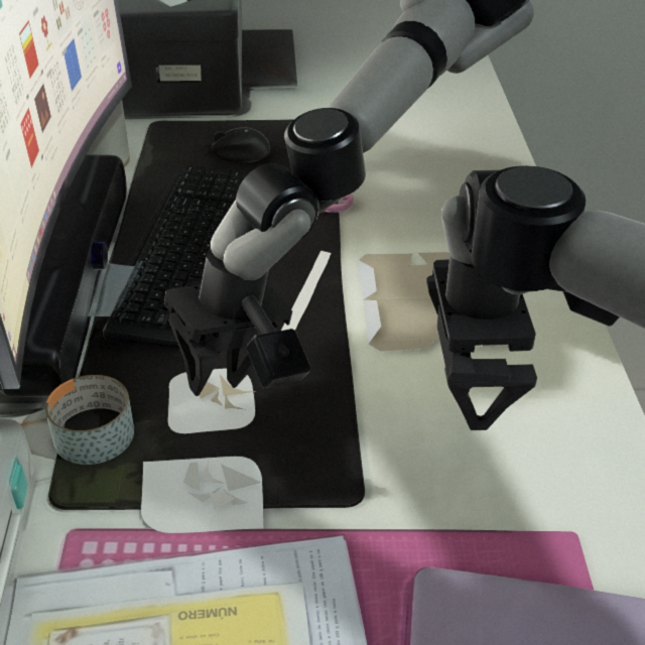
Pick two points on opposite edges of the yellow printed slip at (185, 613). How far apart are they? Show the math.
Physical size: about 21.8 cm
Endpoints: (32, 613), (306, 613)
Apparent size = 306 - 32 = 274 px
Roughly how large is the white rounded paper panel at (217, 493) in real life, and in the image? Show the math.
Physical size: about 10.8 cm
Endpoints: (142, 498), (261, 491)
Apparent size = sqrt((261 - 142)^2 + (498 - 491)^2) = 119 px
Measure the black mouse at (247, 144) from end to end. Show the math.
Physical size: about 8.1 cm
Endpoints: (212, 144), (269, 144)
Apparent size = 269 - 212 = 57 px
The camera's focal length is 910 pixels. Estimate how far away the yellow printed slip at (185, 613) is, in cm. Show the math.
Depth = focal length * physical size / apparent size = 910 * 21.8 / 274 = 72.4 cm
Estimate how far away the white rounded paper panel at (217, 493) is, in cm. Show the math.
Depth = focal length * physical size / apparent size = 910 * 10.8 / 119 = 82.6 cm
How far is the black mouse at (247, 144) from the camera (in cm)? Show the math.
Depth = focal length * physical size / apparent size = 910 * 8.1 / 57 = 129.3 cm
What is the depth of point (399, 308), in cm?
104.2
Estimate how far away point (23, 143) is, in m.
0.839
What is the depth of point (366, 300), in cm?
105.0
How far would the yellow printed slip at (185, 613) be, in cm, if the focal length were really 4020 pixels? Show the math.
Depth = focal length * physical size / apparent size = 4020 * 21.8 / 274 = 319.8 cm
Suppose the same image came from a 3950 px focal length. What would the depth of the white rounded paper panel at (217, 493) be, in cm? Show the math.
Depth = focal length * physical size / apparent size = 3950 * 10.8 / 119 = 358.5 cm
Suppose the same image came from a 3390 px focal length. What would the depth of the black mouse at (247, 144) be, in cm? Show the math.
Depth = focal length * physical size / apparent size = 3390 * 8.1 / 57 = 481.7 cm
